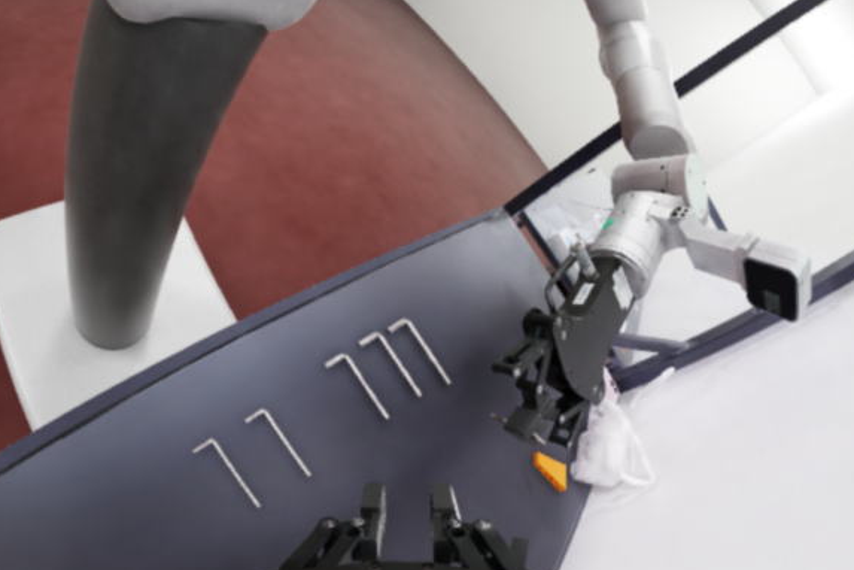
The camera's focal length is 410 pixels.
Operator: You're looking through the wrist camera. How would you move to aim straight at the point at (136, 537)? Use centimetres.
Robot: Left: 16.3cm; down: 5.6cm
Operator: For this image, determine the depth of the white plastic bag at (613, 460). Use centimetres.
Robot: 46.8cm
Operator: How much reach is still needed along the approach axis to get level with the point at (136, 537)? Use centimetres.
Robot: 0.7cm
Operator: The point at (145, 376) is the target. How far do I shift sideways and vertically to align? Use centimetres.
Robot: Left: 17.6cm; up: 2.5cm
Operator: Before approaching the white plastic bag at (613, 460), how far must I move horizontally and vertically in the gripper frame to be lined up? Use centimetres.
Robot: Right: 25.2cm; down: 16.3cm
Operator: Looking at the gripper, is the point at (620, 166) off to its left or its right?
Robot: Right
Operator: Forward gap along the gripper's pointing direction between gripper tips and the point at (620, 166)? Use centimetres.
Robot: 21.9cm
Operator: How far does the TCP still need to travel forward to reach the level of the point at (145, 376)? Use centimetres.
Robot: 7.3cm
